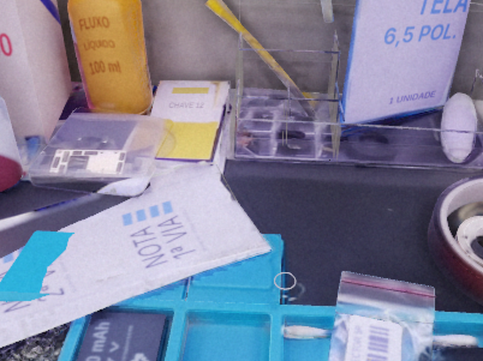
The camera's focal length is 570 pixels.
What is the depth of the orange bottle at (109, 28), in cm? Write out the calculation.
True span ≈ 4.1 cm
Endpoints: (72, 33), (142, 24)
Span in the image = √((142 − 72)² + (33 − 24)²) = 71 px
Distance = focal length × true span ÷ span in the image = 570 × 4.1 ÷ 71 = 32.9 cm
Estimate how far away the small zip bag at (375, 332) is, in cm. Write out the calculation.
True span ≈ 4.2 cm
Endpoints: (332, 326), (432, 341)
Span in the image = √((432 − 332)² + (341 − 326)²) = 101 px
Distance = focal length × true span ÷ span in the image = 570 × 4.2 ÷ 101 = 23.7 cm
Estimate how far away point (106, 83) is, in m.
0.346
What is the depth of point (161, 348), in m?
0.235
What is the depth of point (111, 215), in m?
0.298
